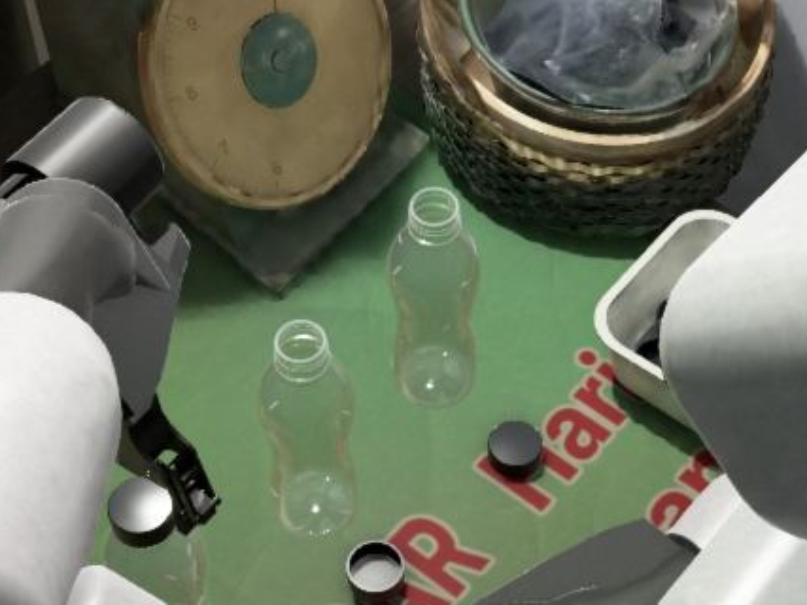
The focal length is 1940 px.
<question>Planning a pinch grasp on the black cap at pixel x=522, y=439: how wide is it? Reply in plain English.</question>
<answer>About 4 cm.</answer>
<question>Planning a pinch grasp on the clear plastic bottle at pixel x=433, y=278: how wide is it? Reply in plain English.</question>
<answer>About 6 cm.</answer>
<question>Could you work out the distance between the black cap at pixel x=522, y=439 and the clear plastic bottle at pixel x=433, y=278? Reply in plain English.</question>
<answer>~16 cm</answer>
